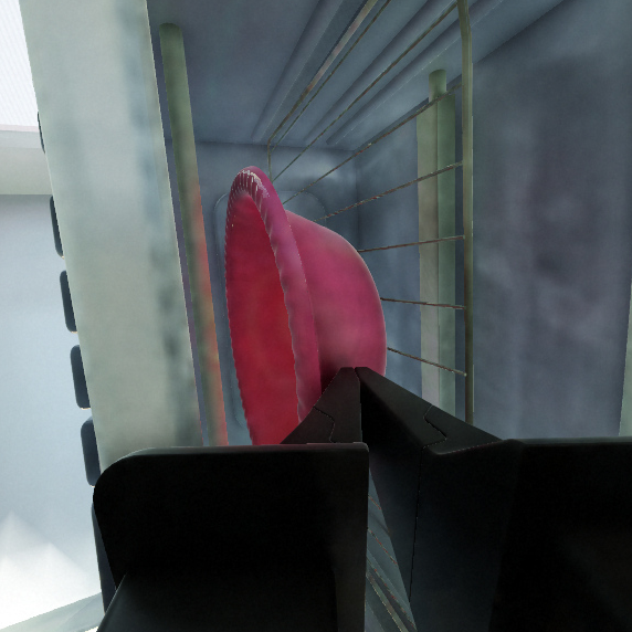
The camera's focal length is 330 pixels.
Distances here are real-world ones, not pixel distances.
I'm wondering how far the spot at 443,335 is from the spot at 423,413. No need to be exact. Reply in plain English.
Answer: Measured in 3D, the distance from the spot at 423,413 to the spot at 443,335 is 14cm.
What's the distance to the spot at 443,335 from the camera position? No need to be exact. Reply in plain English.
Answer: The spot at 443,335 appears at a camera distance of 19cm.
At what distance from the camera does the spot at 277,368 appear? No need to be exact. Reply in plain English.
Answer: By my estimate, the spot at 277,368 is 21cm from the camera.
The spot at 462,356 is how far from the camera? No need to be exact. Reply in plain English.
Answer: Relative to the camera, the spot at 462,356 sits at a depth of 21cm.
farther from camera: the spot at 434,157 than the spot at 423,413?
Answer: yep
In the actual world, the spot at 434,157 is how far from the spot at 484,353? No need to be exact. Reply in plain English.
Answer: The vector from the spot at 434,157 to the spot at 484,353 has a length of 11cm.
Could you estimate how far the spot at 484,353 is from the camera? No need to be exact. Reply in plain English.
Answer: The spot at 484,353 has a depth from the camera of 19cm.
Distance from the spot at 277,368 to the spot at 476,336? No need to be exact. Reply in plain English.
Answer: The distance from the spot at 476,336 to the spot at 277,368 is 12cm.
